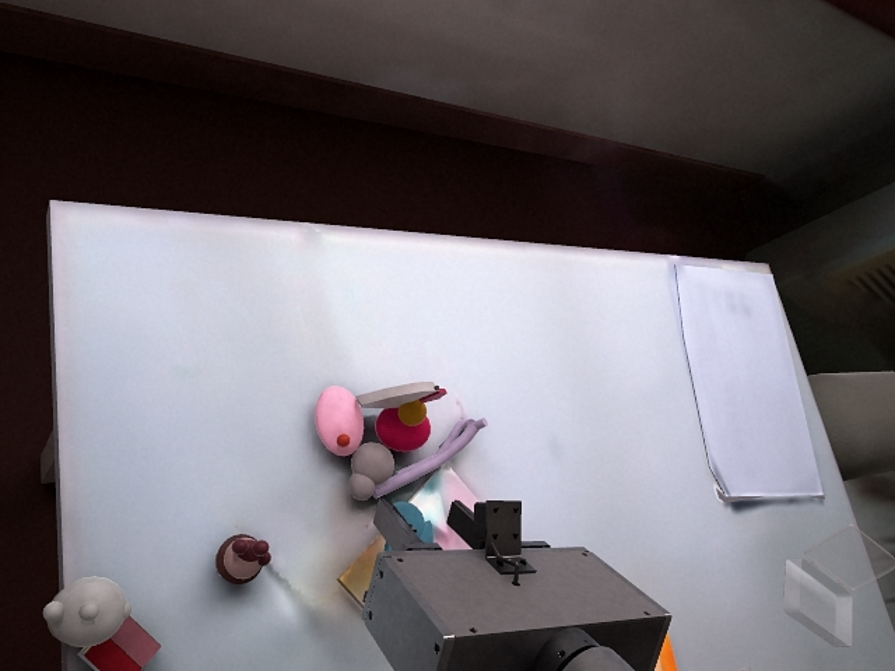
Operator: Judging by the image, how wide do you think the small grey toy located at 379,464 is?
Robot: The small grey toy located at 379,464: about 4.2 centimeters.
Operator: For the clear plastic box located at 828,619 and the lavender curved toy located at 409,473, whose distance to the camera is larger?
Robot: That's the clear plastic box.
Operator: What's the range from the camera to the small grey toy located at 379,464?
Robot: Roughly 53.4 centimeters from the viewpoint.
